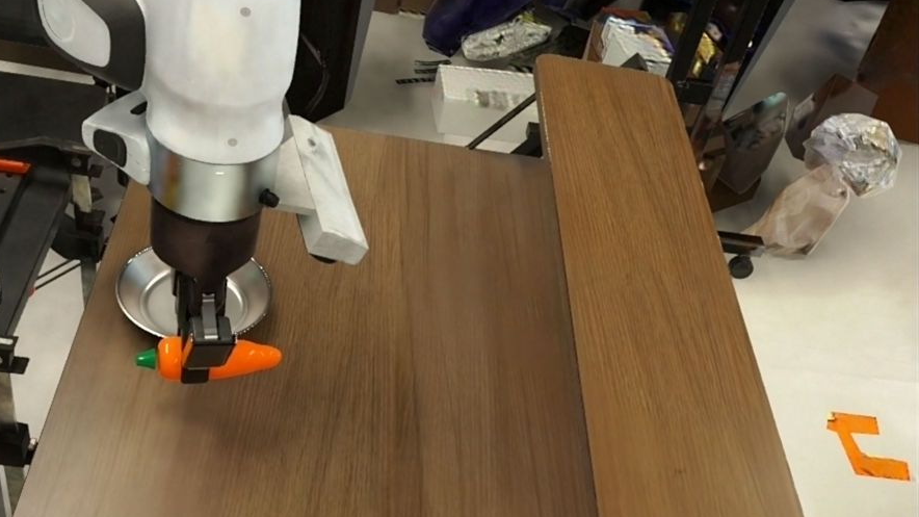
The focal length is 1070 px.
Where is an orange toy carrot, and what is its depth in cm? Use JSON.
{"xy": [167, 364], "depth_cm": 82.1}
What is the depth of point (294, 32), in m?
0.634
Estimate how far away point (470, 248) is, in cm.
108.8
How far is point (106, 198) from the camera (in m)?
2.151
